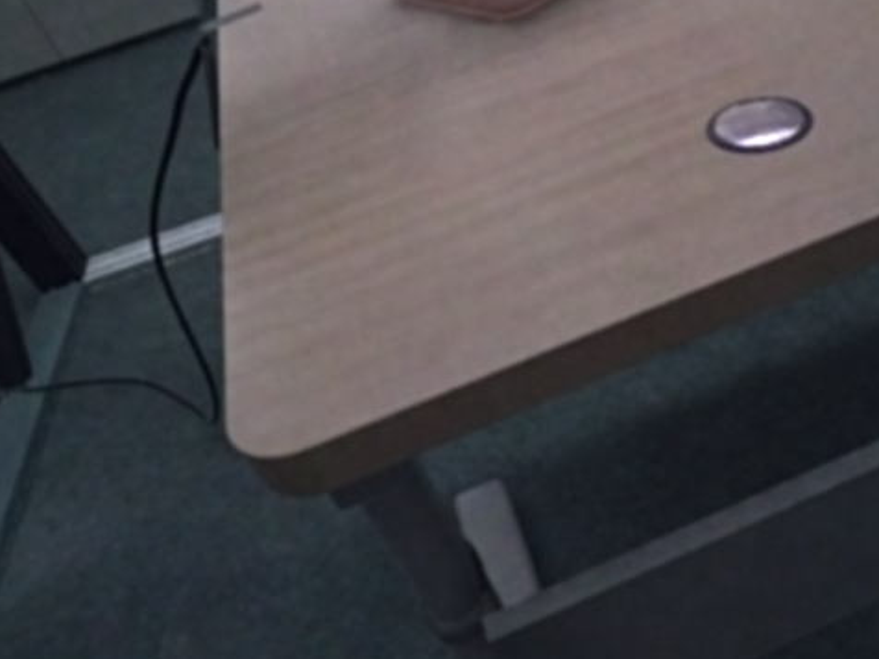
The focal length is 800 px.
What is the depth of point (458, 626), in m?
0.424
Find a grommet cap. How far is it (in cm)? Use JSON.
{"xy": [752, 126], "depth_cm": 35.9}
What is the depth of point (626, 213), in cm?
33.7
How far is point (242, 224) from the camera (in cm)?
39.8
